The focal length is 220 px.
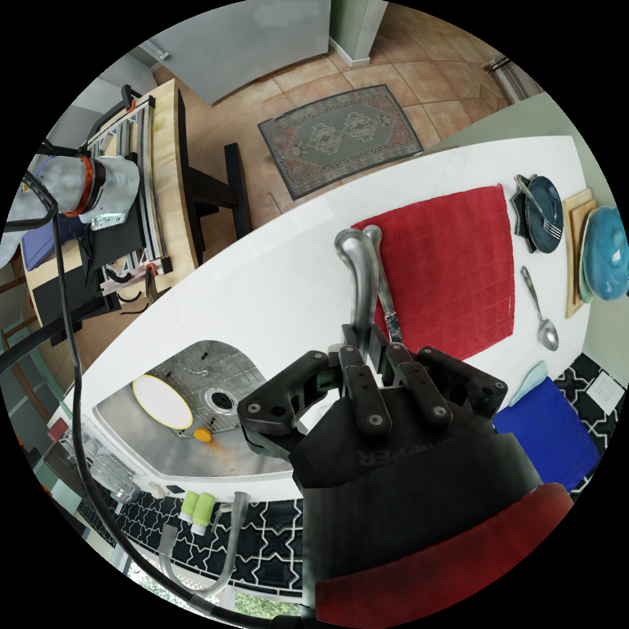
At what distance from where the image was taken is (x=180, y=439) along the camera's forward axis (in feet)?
2.488

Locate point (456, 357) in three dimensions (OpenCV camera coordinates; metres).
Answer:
(0.236, 0.071, 0.312)

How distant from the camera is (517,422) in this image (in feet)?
1.093

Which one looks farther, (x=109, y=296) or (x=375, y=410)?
(x=109, y=296)

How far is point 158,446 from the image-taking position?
0.640m

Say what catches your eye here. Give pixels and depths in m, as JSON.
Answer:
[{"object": "sink rack", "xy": [237, 425], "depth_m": 0.676}, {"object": "white plate", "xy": [161, 399], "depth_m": 0.637}, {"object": "green bottle", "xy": [206, 511], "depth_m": 0.483}, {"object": "silver knife", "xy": [351, 243], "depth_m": 0.130}, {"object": "silver spoon", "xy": [547, 331], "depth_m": 0.291}]

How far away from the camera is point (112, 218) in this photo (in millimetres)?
346

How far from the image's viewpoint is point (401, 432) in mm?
68

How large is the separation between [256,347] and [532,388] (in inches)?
25.90

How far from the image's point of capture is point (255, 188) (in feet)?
3.302

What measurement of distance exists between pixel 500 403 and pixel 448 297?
230mm

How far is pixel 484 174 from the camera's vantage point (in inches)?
8.04

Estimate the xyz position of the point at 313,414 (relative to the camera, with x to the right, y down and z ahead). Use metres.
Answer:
(-0.001, 0.171, 0.356)

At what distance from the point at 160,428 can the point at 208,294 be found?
83.8 cm

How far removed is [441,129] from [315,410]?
153.4cm

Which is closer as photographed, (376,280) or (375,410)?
(375,410)

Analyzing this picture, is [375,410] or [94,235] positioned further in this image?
[94,235]

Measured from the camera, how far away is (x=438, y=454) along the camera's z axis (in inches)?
1.37
